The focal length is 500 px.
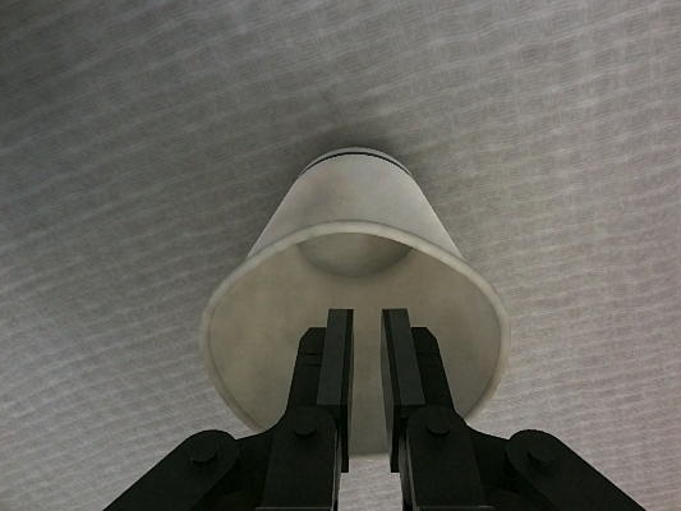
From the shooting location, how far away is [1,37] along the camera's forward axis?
0.548 feet

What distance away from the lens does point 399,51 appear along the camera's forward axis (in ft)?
0.54

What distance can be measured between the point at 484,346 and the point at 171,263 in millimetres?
137

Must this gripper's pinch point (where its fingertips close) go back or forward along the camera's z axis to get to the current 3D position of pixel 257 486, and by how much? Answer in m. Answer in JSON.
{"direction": "back", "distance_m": 0.042}

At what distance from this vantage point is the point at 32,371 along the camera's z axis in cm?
24.4

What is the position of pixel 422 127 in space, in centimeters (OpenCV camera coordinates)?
(2.9, -4.6, 17.7)

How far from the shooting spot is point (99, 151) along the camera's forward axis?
186mm

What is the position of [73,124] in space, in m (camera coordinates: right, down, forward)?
(-0.095, -0.047, 0.181)

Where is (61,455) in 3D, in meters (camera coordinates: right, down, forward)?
(-0.151, 0.109, 0.276)

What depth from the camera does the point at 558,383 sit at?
9.37 inches

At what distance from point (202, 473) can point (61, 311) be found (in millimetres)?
168

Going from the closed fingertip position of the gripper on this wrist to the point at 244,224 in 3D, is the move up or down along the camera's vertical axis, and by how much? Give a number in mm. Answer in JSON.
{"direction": "up", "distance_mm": 39}

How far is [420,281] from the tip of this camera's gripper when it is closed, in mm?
50

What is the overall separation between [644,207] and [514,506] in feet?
0.48

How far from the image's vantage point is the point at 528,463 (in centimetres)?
9.0

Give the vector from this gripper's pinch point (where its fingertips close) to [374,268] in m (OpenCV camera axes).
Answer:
(0.006, -0.021, 0.064)

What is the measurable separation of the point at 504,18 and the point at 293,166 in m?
0.09

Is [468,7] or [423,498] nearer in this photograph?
[423,498]

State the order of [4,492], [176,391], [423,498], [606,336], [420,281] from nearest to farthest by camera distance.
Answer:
1. [423,498]
2. [420,281]
3. [606,336]
4. [176,391]
5. [4,492]

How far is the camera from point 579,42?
160 millimetres

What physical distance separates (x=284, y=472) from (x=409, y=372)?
0.04 meters

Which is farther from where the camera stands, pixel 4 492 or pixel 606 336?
pixel 4 492

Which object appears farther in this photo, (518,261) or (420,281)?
(518,261)

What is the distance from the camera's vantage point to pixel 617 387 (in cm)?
23.8

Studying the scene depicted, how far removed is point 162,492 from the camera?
8.7 centimetres

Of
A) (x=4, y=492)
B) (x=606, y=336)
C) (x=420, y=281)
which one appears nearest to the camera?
(x=420, y=281)

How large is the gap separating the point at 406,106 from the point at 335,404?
111 mm
